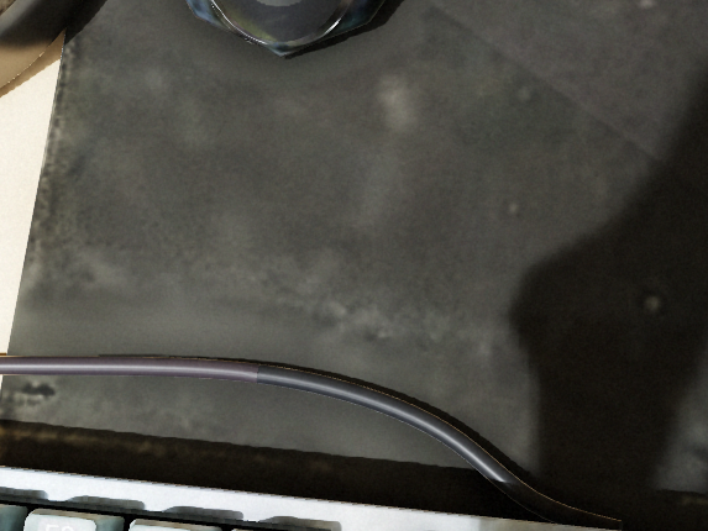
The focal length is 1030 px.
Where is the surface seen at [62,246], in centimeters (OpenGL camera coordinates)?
(-6.9, 0.5, -24.6)

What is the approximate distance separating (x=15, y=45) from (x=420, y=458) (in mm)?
137

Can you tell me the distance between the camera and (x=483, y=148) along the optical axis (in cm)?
25.2

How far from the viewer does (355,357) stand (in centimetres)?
23.8

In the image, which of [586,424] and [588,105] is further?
[588,105]

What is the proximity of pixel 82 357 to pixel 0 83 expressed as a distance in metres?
0.074

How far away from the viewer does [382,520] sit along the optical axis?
20.1 centimetres

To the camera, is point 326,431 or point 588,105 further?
point 588,105

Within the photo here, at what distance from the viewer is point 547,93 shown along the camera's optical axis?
256mm

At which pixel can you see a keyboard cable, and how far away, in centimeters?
(11, 364), 23.4 centimeters

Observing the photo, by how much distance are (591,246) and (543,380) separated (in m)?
0.035

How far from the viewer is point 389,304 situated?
0.242m

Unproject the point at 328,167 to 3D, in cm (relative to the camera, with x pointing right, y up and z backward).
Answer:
(-0.6, 2.4, -25.1)

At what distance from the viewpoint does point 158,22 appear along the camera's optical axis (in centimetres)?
26.2

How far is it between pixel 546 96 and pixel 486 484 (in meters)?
0.096

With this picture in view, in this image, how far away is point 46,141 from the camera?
0.833 ft

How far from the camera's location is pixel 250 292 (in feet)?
0.797

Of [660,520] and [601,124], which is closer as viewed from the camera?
[660,520]
